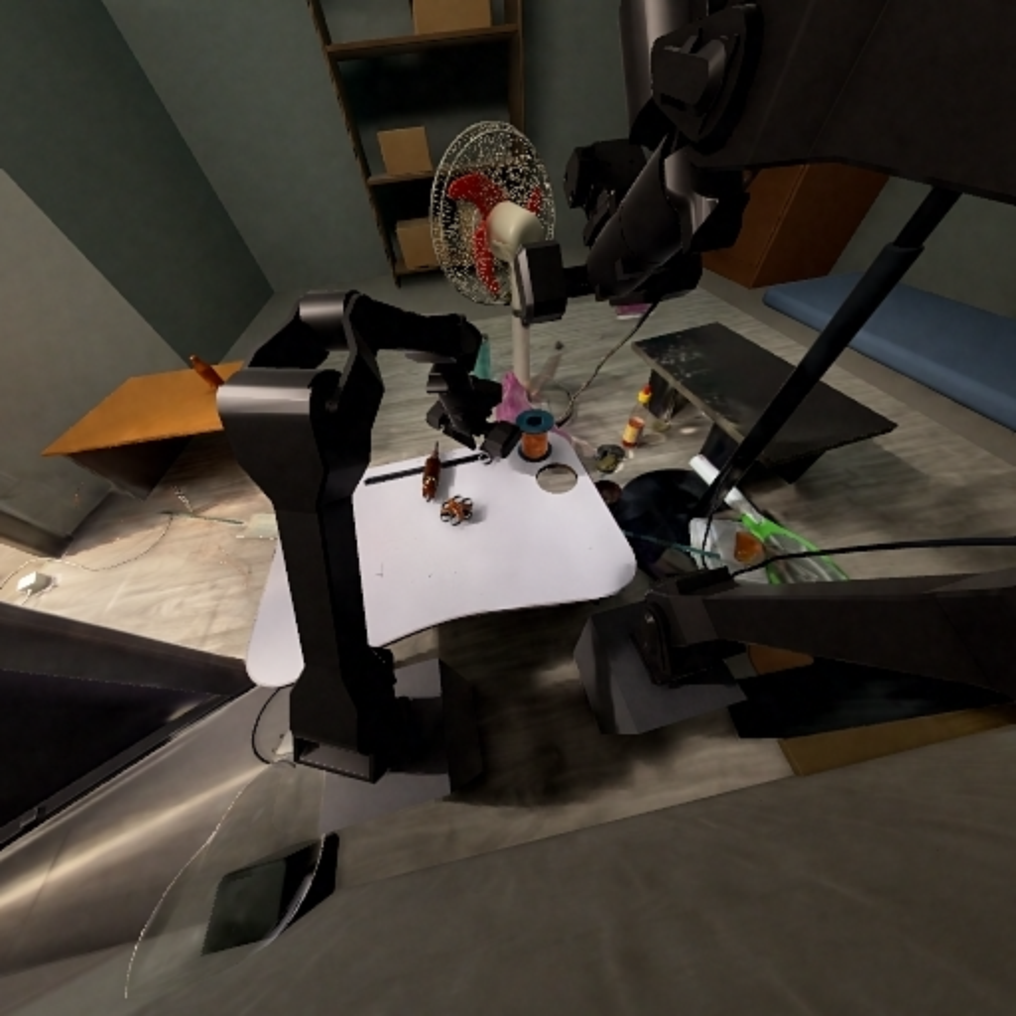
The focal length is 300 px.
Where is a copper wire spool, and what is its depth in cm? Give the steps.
Pixel: (532, 441)
Endpoints: (534, 408), (534, 462)
Size in the image = 462 - 408 = 54 px
Real size ≈ 10.6 cm
Depth = focal length · real size / size in the image = 300 · 10.6 / 54 = 58.9 cm
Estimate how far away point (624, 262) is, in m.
0.244
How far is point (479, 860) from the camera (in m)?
0.447
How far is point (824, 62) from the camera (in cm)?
10.9
